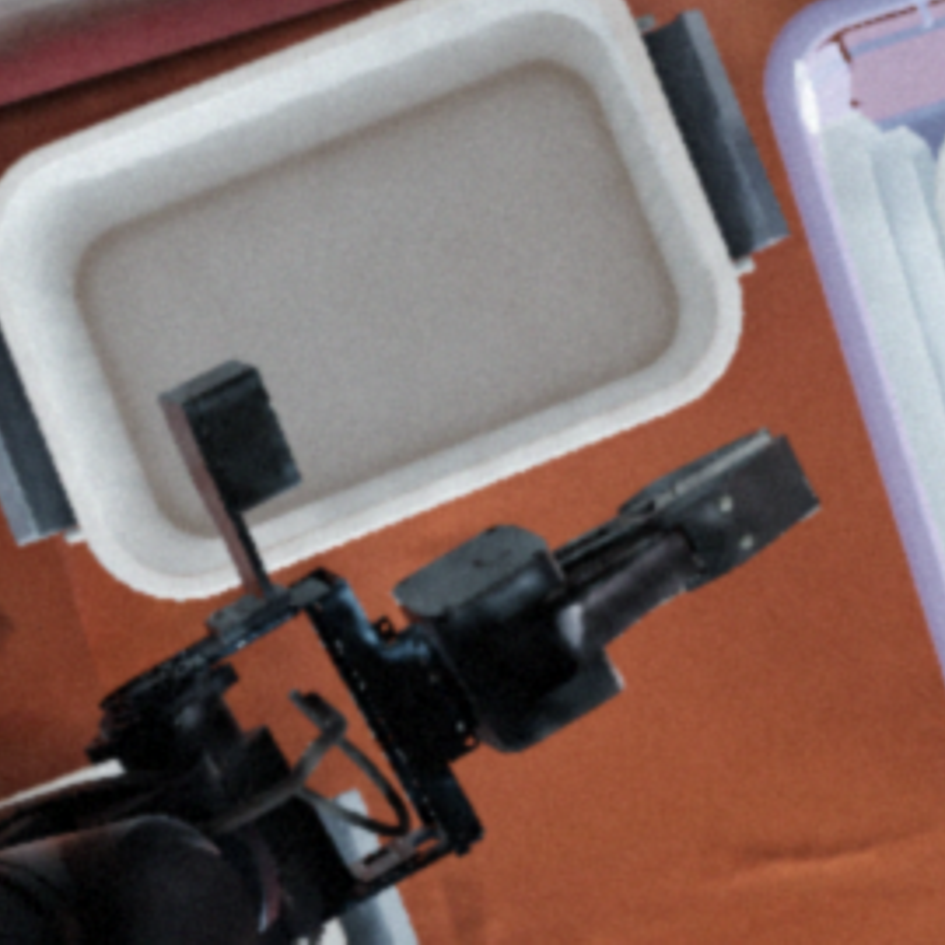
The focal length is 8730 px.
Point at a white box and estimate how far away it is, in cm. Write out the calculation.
Pixel: (484, 222)
Opposite edges: (269, 55), (448, 499)
Span in the image = √((448 - 269)² + (499 - 55)²) = 479 px
True span ≈ 16.4 cm
Depth = focal length · true span / span in the image = 8730 · 16.4 / 479 = 298.9 cm
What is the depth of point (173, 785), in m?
2.823
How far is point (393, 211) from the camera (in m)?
3.108
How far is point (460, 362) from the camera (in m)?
3.104
